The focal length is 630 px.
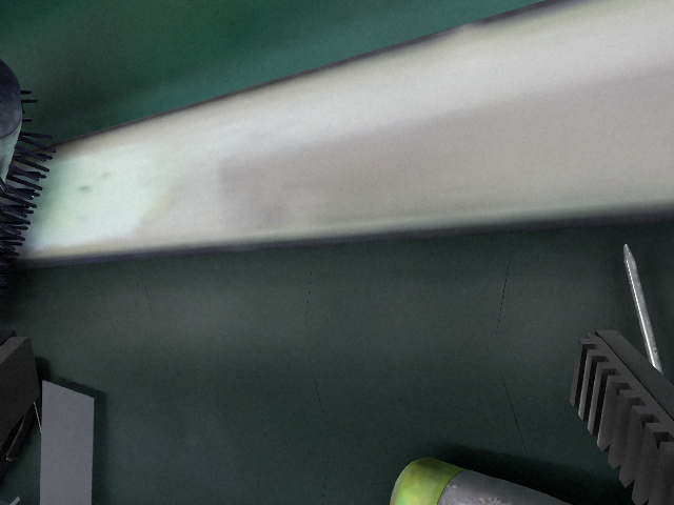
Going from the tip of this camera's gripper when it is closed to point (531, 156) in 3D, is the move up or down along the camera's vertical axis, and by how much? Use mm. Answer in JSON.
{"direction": "up", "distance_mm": 44}

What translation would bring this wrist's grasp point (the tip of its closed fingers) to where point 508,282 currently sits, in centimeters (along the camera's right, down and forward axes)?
(5.3, -1.1, 6.7)

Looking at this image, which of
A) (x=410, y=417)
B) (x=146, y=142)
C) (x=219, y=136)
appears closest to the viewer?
(x=410, y=417)

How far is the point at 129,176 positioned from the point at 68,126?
76 mm

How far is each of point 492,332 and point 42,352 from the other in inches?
9.70

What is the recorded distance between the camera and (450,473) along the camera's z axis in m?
0.171

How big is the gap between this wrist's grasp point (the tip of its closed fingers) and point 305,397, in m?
0.118

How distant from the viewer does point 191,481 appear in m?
0.262

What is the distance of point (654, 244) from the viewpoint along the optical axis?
6.00 inches

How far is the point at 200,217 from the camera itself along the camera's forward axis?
23.6 centimetres

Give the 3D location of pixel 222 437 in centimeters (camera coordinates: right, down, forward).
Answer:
(-4.5, 7.3, 24.8)

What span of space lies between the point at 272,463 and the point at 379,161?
0.395 feet

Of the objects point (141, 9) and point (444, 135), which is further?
point (141, 9)

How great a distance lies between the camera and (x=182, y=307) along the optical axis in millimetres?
257

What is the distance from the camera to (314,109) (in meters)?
0.201

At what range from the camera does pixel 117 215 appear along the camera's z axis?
26.6 centimetres

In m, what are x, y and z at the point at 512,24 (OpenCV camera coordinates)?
(0.045, -0.058, 0.161)

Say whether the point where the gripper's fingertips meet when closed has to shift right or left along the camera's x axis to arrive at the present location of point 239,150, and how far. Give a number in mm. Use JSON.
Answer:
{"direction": "left", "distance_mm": 29}

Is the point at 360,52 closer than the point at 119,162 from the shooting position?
Yes

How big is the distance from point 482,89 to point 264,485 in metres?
0.162

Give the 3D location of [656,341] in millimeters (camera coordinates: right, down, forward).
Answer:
(78, 22, 154)

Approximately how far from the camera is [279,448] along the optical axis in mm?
231

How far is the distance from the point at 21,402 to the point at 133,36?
214 millimetres

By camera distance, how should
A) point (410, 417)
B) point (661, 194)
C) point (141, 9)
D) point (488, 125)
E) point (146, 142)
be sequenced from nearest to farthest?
point (661, 194) < point (488, 125) < point (410, 417) < point (146, 142) < point (141, 9)

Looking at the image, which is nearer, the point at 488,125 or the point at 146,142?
the point at 488,125

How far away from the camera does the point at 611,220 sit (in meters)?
0.151

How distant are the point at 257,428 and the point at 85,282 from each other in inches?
4.70
